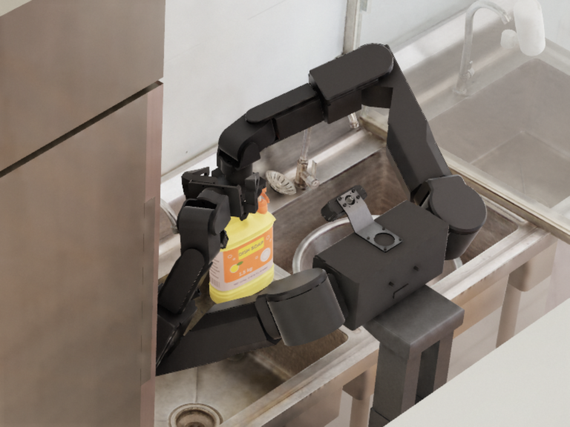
In terms of distance to the camera, between the silver tap near [298, 180] and the spot at pixel [10, 180] the larger belongs to the silver tap near [298, 180].
Out of the spot at pixel [444, 196] and the spot at pixel [22, 227], closest to the camera is the spot at pixel [22, 227].
Weighing the spot at pixel [172, 21] against the spot at pixel [97, 1] for camera distance, the nearer is the spot at pixel [97, 1].
Measured from the camera, the spot at pixel [79, 29] is three hundred twenty-one centimetres away.
The spot at pixel [394, 242] sits three hundred ninety-four centimetres from the camera.
